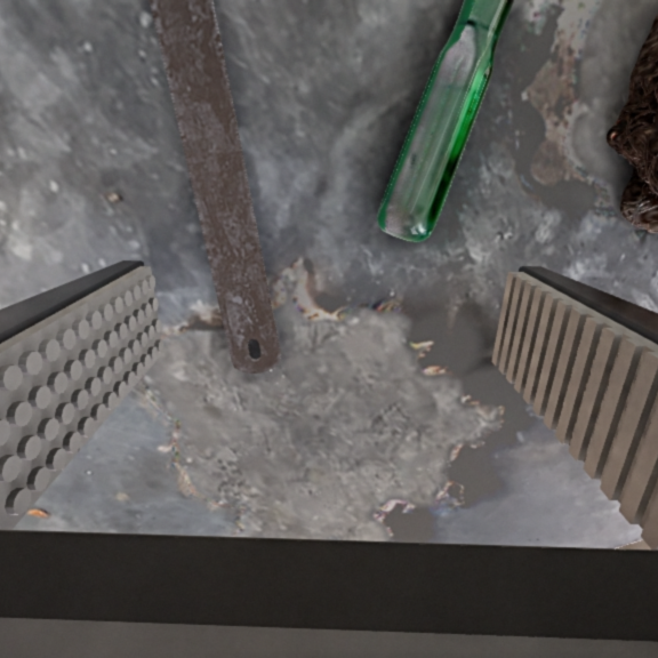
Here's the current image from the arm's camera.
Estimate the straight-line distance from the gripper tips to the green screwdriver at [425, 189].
around 8.2 centimeters
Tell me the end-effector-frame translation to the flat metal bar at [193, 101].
left by 5.6 centimeters, up by 5.7 centimeters, forward by 9.3 centimeters
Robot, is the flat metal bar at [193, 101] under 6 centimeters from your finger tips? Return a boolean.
false
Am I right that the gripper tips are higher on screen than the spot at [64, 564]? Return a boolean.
true
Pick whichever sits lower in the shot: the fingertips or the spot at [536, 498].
the spot at [536, 498]
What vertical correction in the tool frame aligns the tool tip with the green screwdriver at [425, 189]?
up by 2.3 centimeters
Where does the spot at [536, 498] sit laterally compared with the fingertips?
right by 12.1 centimeters
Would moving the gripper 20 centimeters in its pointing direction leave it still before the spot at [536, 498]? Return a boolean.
false
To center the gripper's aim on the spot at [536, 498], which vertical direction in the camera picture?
down
